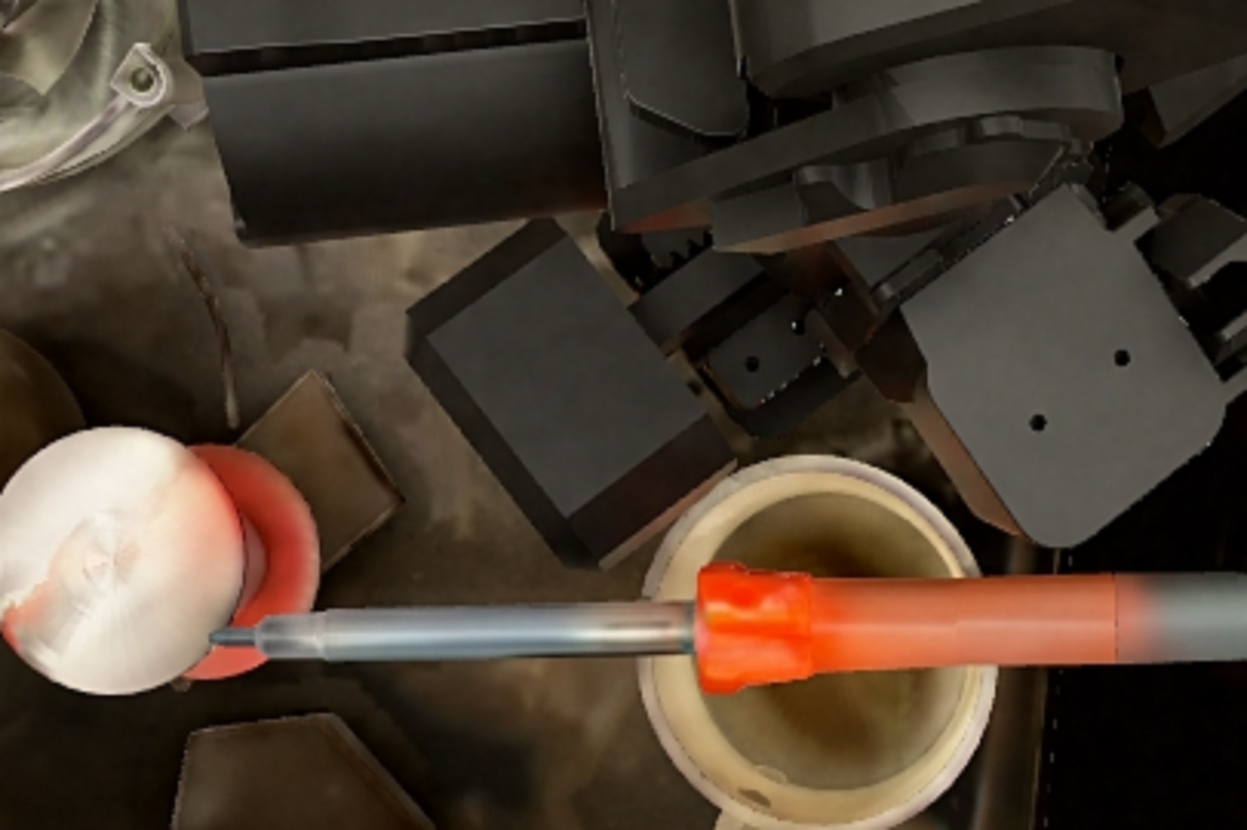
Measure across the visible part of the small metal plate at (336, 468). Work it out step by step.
Physical size ≈ 3.9 cm
Edge pixels: (273, 403), (368, 534)
Size in pixels = √((368 - 273)² + (534 - 403)²) = 162 px
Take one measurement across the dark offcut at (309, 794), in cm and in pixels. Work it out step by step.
Physical size ≈ 5.5 cm
Edge pixels: (181, 779), (417, 807)
Size in pixels = √((417 - 181)² + (807 - 779)²) = 238 px
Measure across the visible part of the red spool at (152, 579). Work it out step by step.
Physical size ≈ 5.4 cm
Edge pixels: (152, 430), (152, 687)
Size in pixels = 687 - 430 = 257 px
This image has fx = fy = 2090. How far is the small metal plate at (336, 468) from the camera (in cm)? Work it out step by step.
Depth = focal length · physical size / size in pixels = 2090 · 3.9 / 162 = 50.3 cm
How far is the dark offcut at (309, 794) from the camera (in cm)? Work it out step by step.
Depth = focal length · physical size / size in pixels = 2090 · 5.5 / 238 = 48.3 cm
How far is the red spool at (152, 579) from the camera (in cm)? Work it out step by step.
Depth = focal length · physical size / size in pixels = 2090 · 5.4 / 257 = 43.9 cm
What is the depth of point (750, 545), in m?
0.50
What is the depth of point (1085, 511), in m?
0.39
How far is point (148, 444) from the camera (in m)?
0.44
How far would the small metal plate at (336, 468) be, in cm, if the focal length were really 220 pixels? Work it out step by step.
Depth = focal length · physical size / size in pixels = 220 · 3.9 / 162 = 5.3 cm
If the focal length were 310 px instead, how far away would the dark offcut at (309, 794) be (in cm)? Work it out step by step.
Depth = focal length · physical size / size in pixels = 310 · 5.5 / 238 = 7.2 cm
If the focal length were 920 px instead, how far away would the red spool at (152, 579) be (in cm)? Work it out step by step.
Depth = focal length · physical size / size in pixels = 920 · 5.4 / 257 = 19.3 cm
